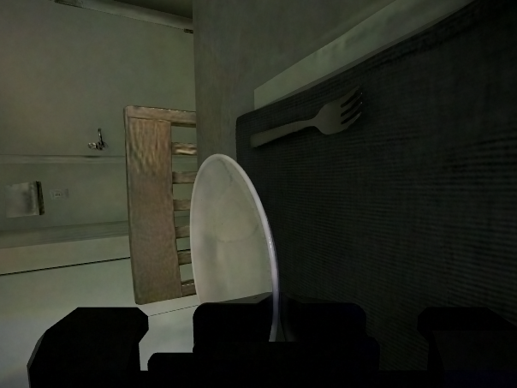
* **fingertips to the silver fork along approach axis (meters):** 0.048
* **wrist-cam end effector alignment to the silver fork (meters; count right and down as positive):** [0.045, -0.129]
